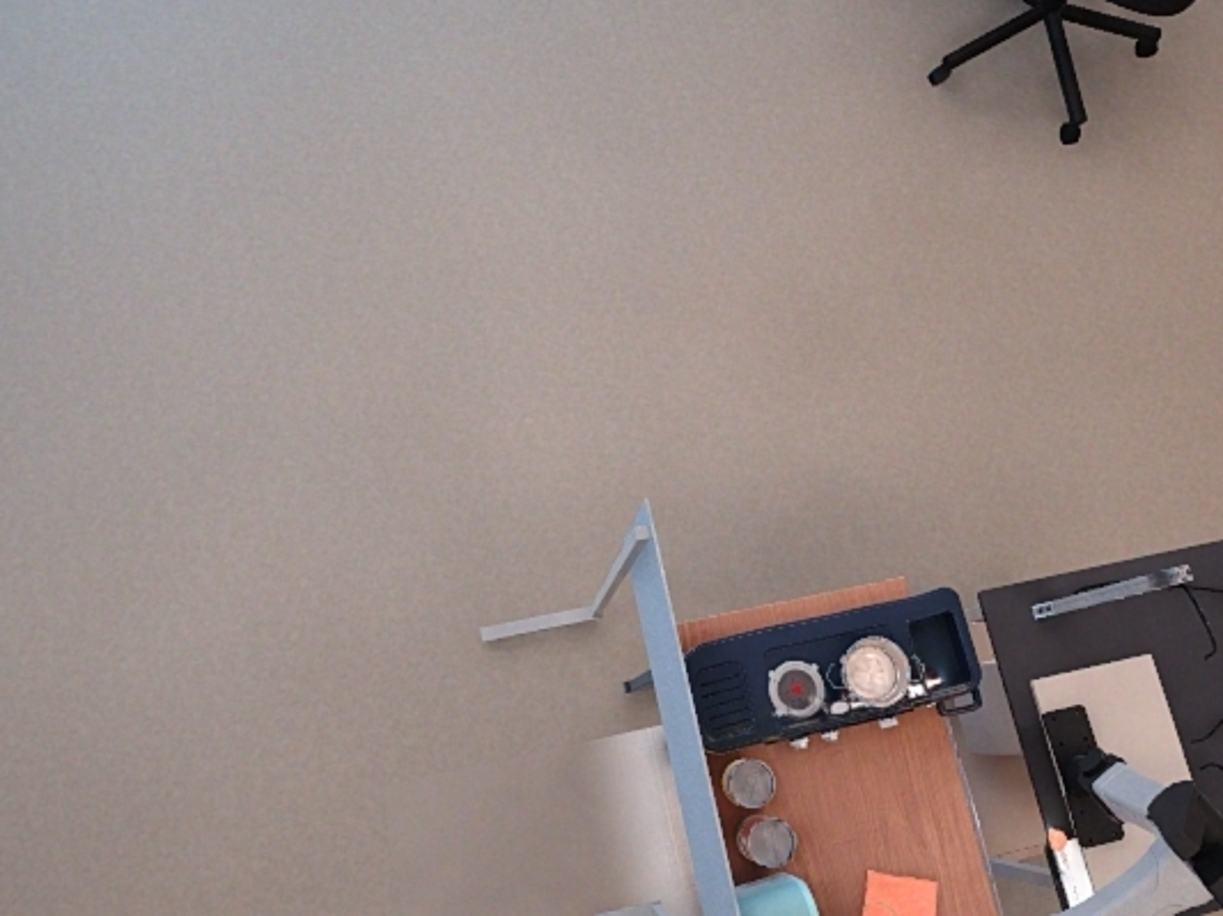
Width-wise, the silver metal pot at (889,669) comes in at 0.3 feet.
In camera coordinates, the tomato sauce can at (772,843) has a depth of 4.9 feet.
